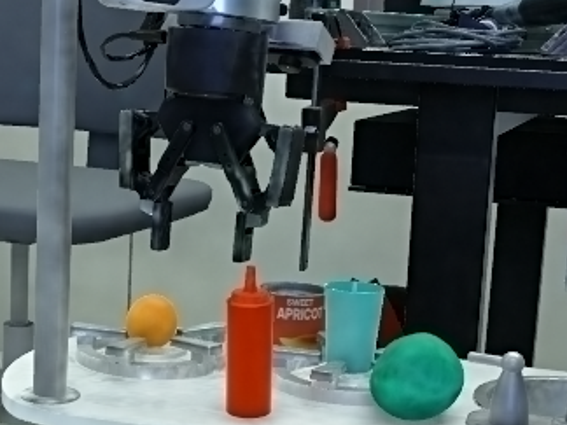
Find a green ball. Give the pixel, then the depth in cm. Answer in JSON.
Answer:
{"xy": [408, 371], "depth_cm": 94.7}

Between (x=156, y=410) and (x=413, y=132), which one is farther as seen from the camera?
(x=413, y=132)

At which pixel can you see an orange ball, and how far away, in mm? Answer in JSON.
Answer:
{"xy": [154, 329], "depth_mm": 1080}

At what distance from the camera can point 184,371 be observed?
1.048 metres

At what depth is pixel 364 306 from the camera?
40.63 inches

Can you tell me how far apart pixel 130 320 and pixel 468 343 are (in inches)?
17.52

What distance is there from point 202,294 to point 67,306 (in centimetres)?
175.4

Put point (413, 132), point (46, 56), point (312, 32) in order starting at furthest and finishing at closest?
point (413, 132) → point (312, 32) → point (46, 56)

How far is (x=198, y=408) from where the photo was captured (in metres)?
0.969

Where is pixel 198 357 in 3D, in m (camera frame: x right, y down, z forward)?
(-0.069, 0.118, 1.060)

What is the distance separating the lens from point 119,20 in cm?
223.1

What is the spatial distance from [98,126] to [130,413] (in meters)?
1.361

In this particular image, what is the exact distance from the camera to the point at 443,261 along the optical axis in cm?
138.5

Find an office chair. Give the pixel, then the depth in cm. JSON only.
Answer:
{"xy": [2, 191], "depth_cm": 186.7}

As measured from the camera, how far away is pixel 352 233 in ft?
8.634

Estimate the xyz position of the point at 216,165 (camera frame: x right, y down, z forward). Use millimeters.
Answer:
(-50, -35, 973)

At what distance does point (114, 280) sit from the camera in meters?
2.750

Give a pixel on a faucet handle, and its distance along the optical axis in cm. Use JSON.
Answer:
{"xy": [503, 415], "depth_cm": 91.1}

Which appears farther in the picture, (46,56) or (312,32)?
(312,32)

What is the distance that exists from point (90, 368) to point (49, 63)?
0.267 m

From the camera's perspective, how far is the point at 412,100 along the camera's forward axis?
1.390 m
